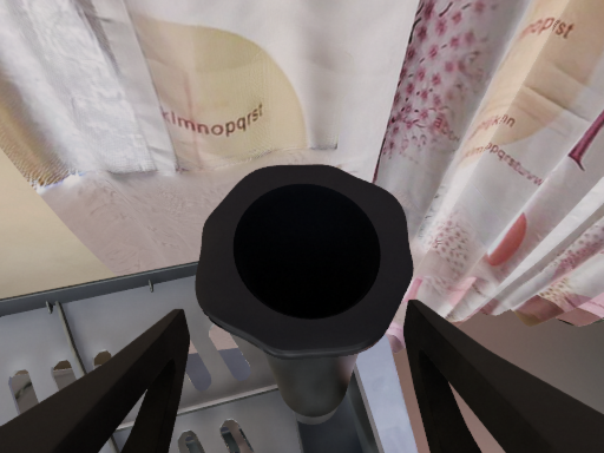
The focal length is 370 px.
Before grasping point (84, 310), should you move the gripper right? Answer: no
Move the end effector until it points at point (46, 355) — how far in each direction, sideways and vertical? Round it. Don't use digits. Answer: eleven centimetres to the left and five centimetres down
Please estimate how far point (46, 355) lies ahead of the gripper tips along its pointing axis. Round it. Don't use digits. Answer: three centimetres
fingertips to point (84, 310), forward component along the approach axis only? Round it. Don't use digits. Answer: five centimetres
